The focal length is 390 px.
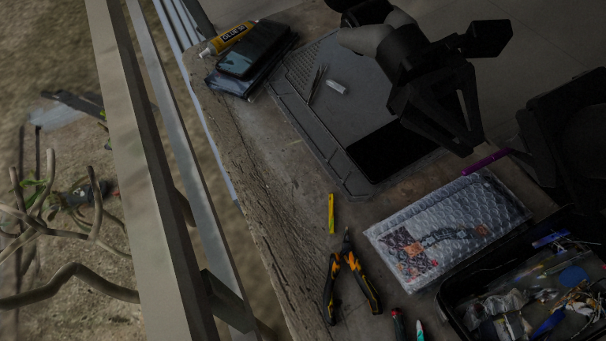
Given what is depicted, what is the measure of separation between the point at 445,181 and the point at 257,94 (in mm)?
359

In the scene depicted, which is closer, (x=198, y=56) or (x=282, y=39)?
(x=282, y=39)

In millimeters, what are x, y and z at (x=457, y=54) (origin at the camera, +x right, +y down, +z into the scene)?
(154, -115, 386)

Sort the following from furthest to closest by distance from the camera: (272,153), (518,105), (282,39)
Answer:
1. (518,105)
2. (282,39)
3. (272,153)

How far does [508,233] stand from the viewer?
0.48 metres

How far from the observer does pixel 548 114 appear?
29.6 centimetres

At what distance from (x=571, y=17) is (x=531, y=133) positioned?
1455 millimetres

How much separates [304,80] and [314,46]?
9.1 centimetres

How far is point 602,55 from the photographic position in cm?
129.3

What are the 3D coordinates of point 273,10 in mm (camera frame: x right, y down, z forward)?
(-138, -743, 1801)

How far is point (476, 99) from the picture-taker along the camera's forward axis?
38.0 centimetres

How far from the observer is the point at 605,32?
1.34m

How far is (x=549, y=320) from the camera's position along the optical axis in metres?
0.41

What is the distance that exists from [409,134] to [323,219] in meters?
0.18

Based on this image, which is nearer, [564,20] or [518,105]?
[518,105]

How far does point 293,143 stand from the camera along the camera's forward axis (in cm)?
62.4

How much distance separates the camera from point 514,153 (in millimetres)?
383
